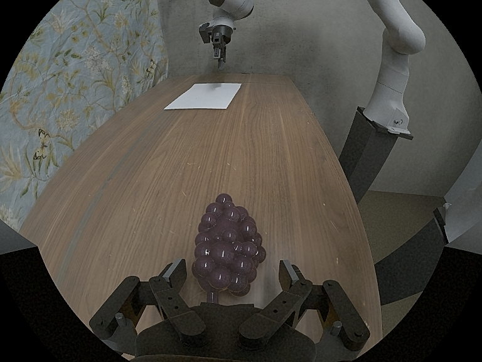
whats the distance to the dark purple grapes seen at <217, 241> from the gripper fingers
about 3 cm
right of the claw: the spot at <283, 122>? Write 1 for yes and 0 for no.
1
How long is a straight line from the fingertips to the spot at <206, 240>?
about 4 cm
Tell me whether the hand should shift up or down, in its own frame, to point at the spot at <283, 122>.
up
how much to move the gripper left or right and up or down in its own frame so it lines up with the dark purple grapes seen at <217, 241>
1 cm left, 2 cm up
